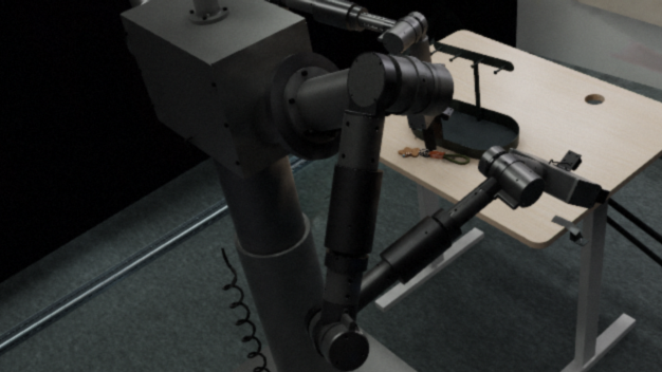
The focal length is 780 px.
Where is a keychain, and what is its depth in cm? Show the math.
Pixel: (416, 153)
Opposite edges: (398, 151), (469, 160)
Span in the image = √((469 − 398)² + (160 − 151)²) = 72 px
Physical span ≈ 17.9 cm
Depth = focal length × physical span / span in the image = 780 × 17.9 / 72 = 193.9 cm
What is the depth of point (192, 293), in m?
2.72
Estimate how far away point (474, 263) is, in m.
2.67
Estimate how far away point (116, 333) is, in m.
2.61
